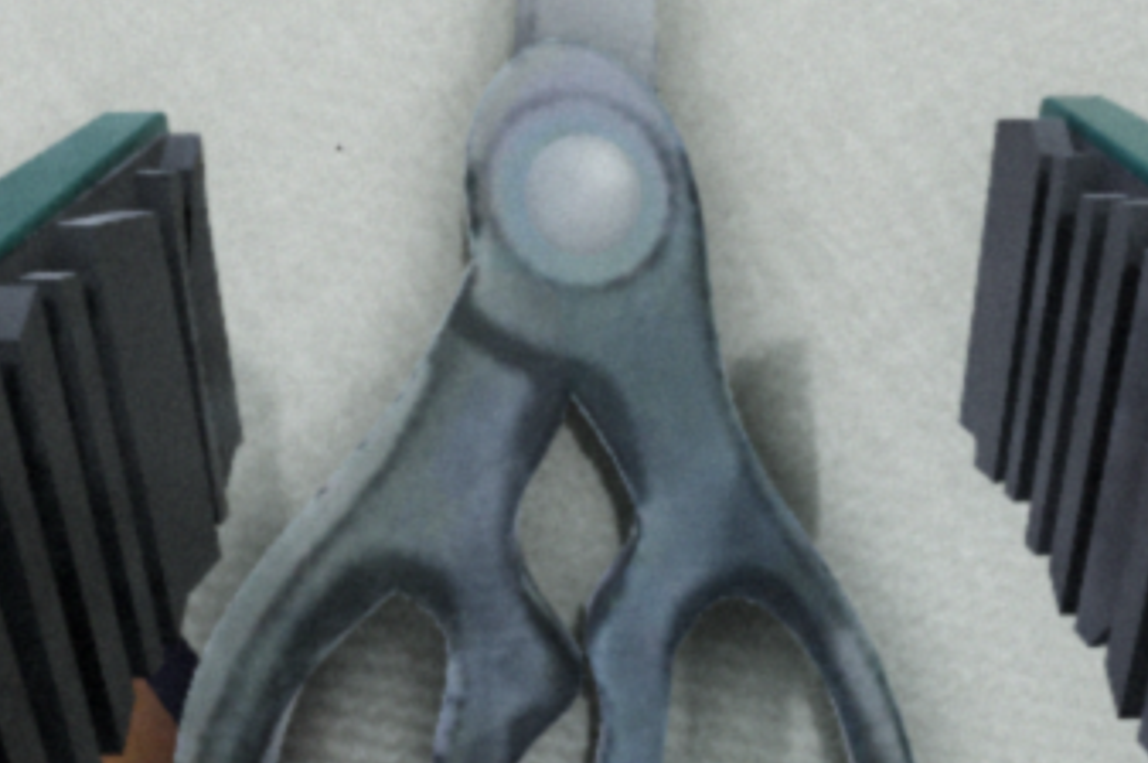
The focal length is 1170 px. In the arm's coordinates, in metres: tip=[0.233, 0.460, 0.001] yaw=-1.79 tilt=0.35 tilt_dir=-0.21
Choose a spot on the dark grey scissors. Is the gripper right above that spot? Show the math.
Dark grey scissors: at (550, 182)
Going straight down, the gripper lands at: (603, 259)
Offset right in the picture ≈ -0.005 m
Offset up in the picture ≈ 0.008 m
Picture right, in the arm's axes = (cos(yaw), sin(yaw)) = (cos(-1.79), sin(-1.79)) = (-0.217, -0.976)
Picture up, in the arm's axes = (-sin(yaw), cos(yaw)) = (0.976, -0.217)
Move = offset right * picture right + offset up * picture up = -0.005 * (-0.217, -0.976) + 0.008 * (0.976, -0.217) = (0.009, 0.003) m
Goal = tip + move = (0.233, 0.460) + (0.009, 0.003) = (0.242, 0.463) m
Distance to move = sqrt(0.009^2 + 0.003^2) = 0.009 m
Lined up (within 0.02 m)? 0.009 < 0.02, so yes
